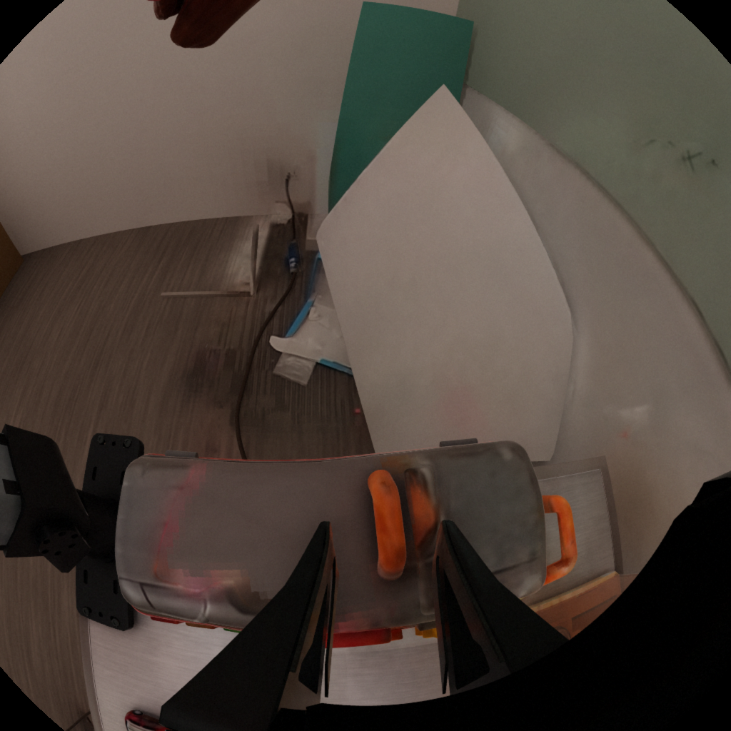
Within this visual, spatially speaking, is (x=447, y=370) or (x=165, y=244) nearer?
(x=447, y=370)

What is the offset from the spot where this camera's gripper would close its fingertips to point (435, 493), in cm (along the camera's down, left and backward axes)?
(0.8, -3.0, -5.7)

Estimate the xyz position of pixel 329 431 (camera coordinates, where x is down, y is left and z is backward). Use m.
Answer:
(0.211, 0.115, -1.022)

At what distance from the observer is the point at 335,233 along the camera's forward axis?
3.498 ft

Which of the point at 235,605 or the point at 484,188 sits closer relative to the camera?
the point at 235,605

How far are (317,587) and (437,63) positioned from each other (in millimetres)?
1260

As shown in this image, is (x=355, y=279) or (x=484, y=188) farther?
(x=355, y=279)

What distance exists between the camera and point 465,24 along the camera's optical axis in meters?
0.600

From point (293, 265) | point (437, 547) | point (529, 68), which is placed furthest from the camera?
point (293, 265)

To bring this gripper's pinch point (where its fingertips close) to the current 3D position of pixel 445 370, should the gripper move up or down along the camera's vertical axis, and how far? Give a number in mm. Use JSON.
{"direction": "up", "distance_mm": 48}

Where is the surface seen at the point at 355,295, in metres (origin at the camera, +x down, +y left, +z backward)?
(-0.217, 0.030, -1.002)

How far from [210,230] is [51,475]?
5.551 feet

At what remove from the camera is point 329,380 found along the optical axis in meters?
1.116

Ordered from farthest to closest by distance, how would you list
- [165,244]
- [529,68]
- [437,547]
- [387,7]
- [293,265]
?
[165,244] > [293,265] > [387,7] > [529,68] > [437,547]

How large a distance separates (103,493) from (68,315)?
1.574m

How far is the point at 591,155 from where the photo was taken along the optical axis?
0.401m

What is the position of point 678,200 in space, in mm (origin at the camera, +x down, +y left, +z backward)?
(-225, -428, -256)

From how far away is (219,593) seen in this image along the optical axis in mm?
125

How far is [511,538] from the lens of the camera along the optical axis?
0.148 meters

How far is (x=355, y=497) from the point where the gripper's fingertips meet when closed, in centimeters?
5.8

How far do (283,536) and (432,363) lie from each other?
2.243ft

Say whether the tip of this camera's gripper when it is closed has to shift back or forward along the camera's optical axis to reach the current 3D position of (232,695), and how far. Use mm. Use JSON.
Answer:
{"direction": "back", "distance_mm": 69}

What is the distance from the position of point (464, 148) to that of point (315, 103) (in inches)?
34.69

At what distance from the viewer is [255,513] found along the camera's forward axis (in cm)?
15.0

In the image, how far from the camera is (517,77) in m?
0.528

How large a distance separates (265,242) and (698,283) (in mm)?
1601

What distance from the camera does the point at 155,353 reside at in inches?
43.14
